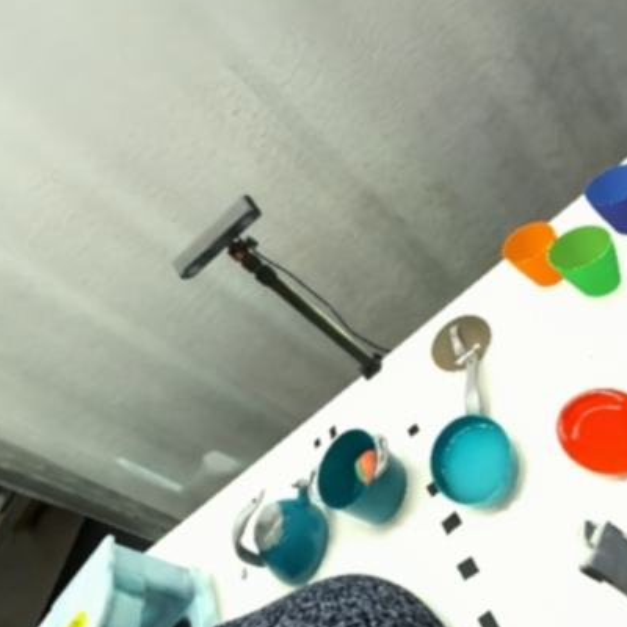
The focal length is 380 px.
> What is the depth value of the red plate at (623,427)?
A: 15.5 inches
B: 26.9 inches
A
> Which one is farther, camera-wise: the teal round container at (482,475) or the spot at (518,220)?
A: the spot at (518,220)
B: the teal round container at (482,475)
A
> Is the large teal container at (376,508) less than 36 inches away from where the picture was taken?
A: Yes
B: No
A
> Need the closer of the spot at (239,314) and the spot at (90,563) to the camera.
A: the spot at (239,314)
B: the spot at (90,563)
B
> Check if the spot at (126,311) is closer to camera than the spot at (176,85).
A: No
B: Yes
A
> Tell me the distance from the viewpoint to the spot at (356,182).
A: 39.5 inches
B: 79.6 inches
A
